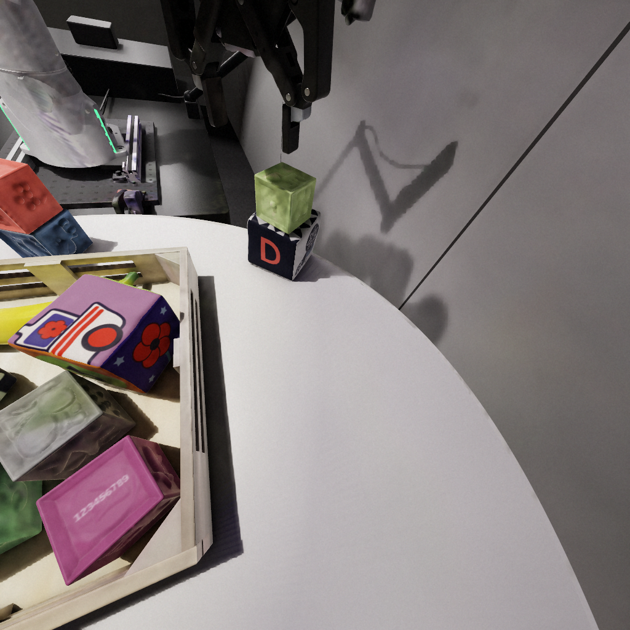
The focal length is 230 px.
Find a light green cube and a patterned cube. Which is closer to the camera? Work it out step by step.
Light green cube: pixel (290, 209), depth ≈ 26.5 cm
Patterned cube: pixel (278, 260), depth ≈ 32.9 cm
Depths: 26.5 < 32.9
Closer: light green cube
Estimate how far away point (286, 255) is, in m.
0.315
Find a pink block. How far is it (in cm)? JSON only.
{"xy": [141, 469], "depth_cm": 15.8}
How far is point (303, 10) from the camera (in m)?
0.149
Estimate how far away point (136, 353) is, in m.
0.195
